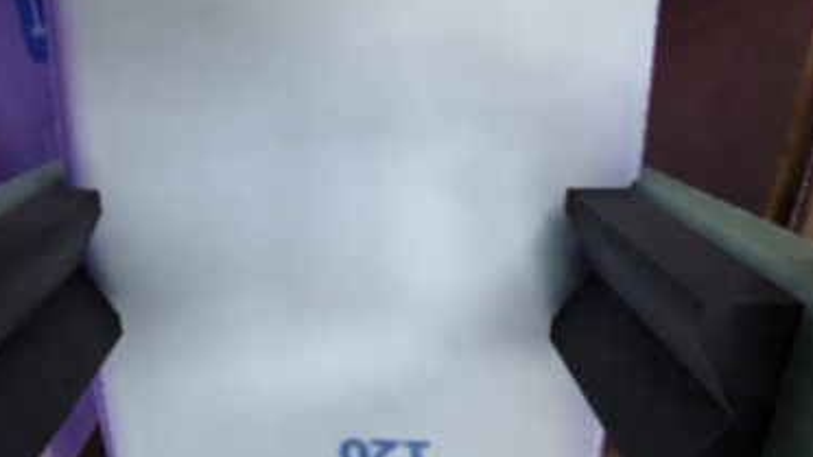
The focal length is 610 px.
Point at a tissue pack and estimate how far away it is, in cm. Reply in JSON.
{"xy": [339, 47], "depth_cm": 7.2}
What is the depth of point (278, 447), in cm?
9.3
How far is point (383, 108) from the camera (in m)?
0.074
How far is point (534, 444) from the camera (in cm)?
8.9
